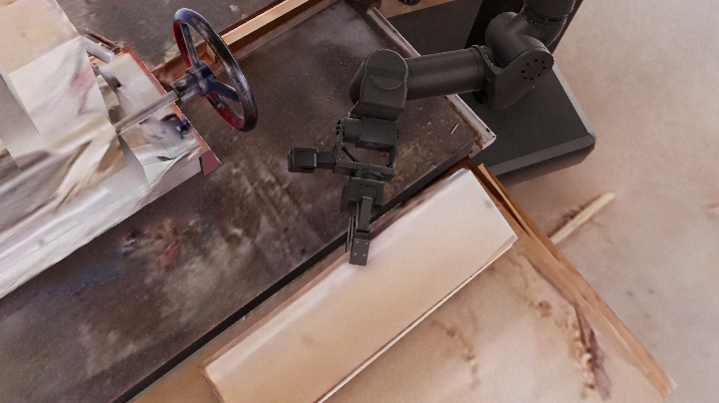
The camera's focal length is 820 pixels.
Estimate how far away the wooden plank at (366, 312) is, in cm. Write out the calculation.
Actual size ≈ 14.4 cm
Edge pixels: (330, 265), (388, 341)
Size in pixels = √((388 - 330)² + (341 - 265)²) = 96 px
Distance from the camera = focal length × actual size / size in pixels = 820 × 14.4 / 96 = 123.0 cm
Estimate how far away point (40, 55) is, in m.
1.066
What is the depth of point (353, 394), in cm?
129.5
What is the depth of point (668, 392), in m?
1.354
